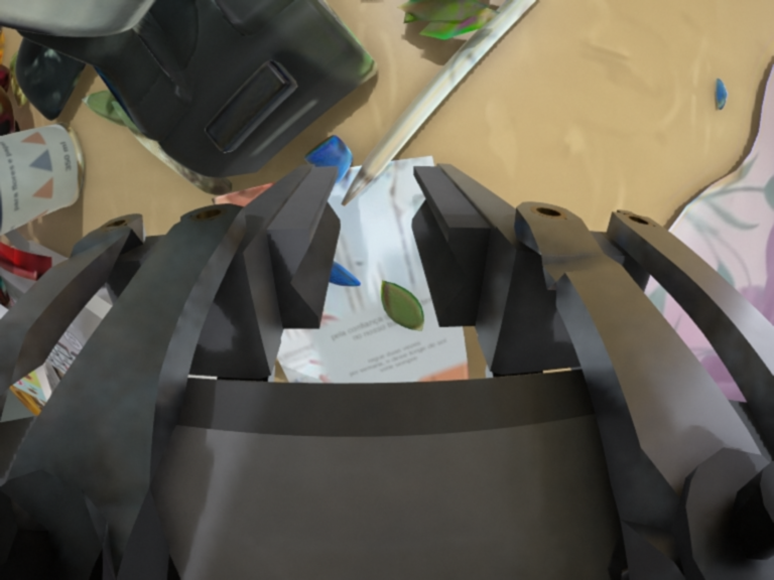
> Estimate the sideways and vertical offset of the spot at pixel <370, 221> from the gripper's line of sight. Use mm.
2 mm left / 21 mm down
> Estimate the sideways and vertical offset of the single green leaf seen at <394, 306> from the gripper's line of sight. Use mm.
8 mm right / 61 mm down
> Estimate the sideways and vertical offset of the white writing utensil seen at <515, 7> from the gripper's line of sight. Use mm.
54 mm right / 74 mm up
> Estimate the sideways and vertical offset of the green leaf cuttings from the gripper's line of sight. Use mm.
28 mm right / 63 mm up
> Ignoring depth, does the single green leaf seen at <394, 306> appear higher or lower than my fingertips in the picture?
lower
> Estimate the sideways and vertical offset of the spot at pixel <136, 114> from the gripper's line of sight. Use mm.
85 mm left / 37 mm up
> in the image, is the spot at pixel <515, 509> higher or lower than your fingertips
lower
